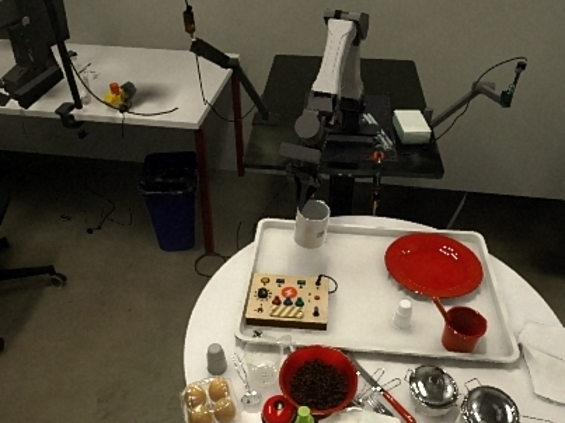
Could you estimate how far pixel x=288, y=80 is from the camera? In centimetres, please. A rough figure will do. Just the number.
198
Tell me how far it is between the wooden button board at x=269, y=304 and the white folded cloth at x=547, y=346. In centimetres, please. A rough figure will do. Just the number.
64
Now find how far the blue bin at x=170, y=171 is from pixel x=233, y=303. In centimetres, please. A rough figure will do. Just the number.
127
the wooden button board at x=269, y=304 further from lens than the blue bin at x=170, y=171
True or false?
False.
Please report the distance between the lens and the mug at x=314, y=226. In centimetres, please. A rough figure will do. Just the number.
120
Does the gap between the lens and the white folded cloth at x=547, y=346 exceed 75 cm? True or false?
True.
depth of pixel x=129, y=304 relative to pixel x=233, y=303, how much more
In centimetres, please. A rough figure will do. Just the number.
97
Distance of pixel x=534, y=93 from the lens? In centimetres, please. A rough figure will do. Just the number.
251
